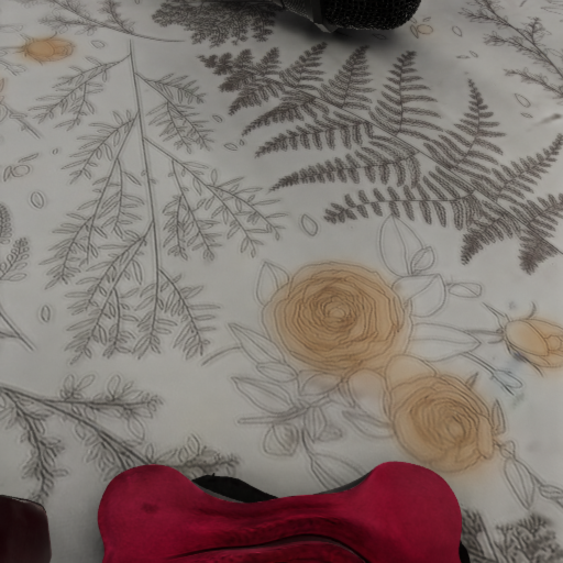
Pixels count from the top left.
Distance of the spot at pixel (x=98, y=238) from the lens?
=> 19.8 centimetres
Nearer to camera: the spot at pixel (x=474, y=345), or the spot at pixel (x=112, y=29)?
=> The spot at pixel (x=474, y=345)
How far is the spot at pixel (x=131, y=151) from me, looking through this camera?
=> 22.3 centimetres
